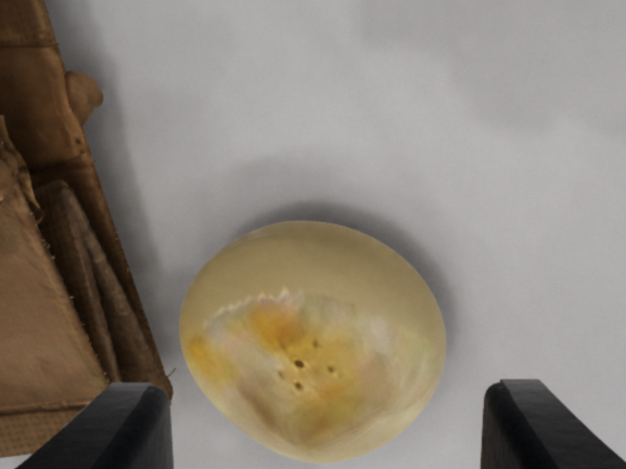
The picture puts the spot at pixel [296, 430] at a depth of 28.6 cm.
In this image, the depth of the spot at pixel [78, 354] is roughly 29.8 cm.
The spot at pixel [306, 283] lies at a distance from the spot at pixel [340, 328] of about 1.5 cm.
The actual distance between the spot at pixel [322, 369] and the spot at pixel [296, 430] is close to 2.2 cm.
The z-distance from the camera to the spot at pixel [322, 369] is 27.7 cm.
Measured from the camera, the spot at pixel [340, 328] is 27.3 cm away.
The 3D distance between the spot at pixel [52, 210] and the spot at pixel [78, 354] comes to 4.3 cm.
